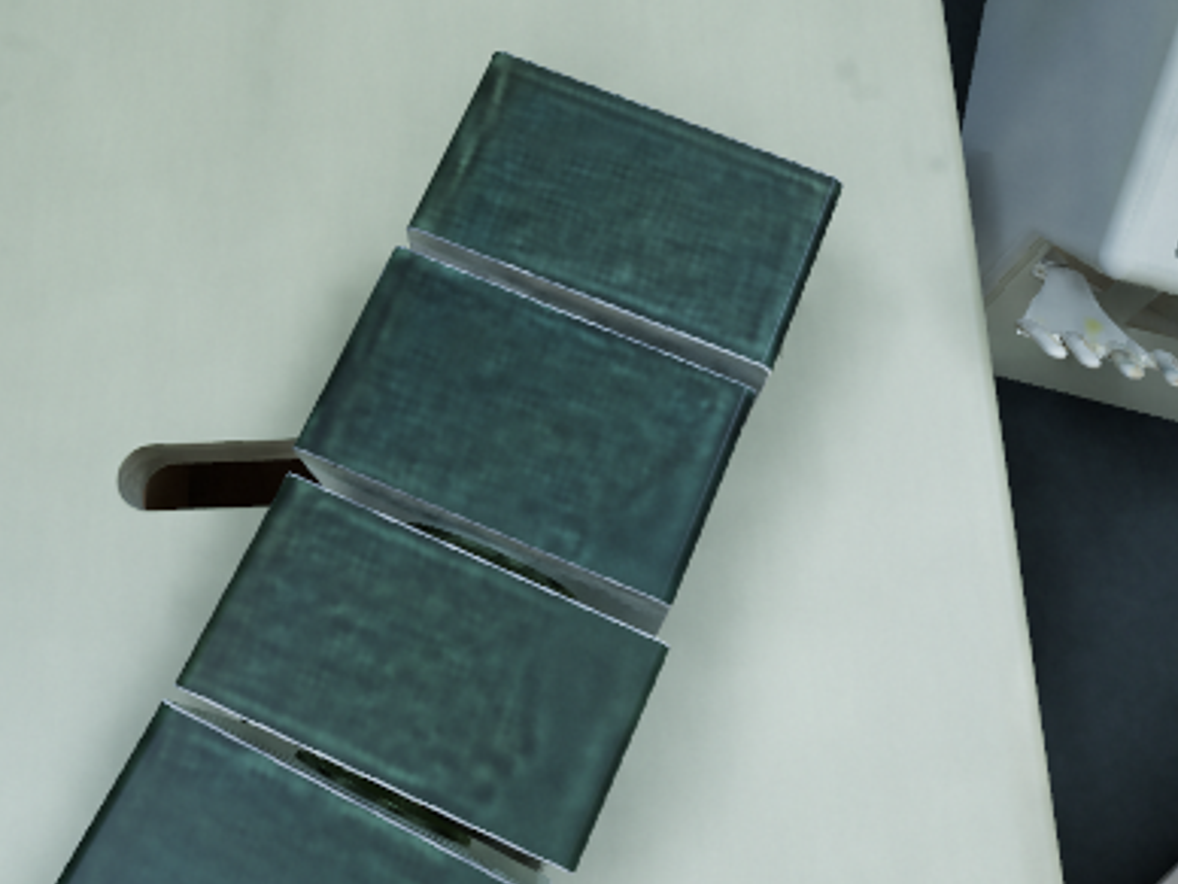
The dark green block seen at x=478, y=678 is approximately 20 millimeters in width.
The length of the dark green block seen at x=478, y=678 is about 36 millimeters.
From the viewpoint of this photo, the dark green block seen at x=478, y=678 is 104 millimeters away.
